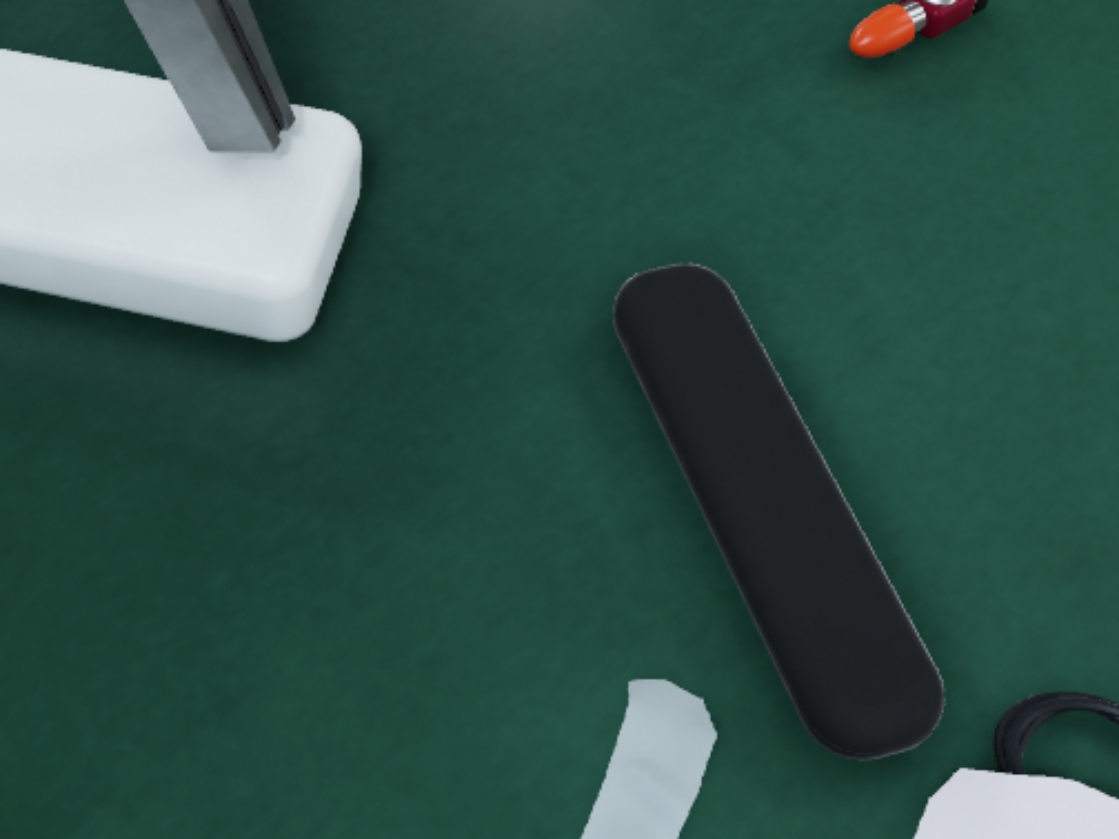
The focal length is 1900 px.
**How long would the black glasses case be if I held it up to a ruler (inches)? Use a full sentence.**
At full length, the black glasses case measures close to 5.5 in.

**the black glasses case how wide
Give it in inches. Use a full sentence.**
The black glasses case measures 1.3 in across.

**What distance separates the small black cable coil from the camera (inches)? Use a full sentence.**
The range from the camera to the small black cable coil is 17.0 in.

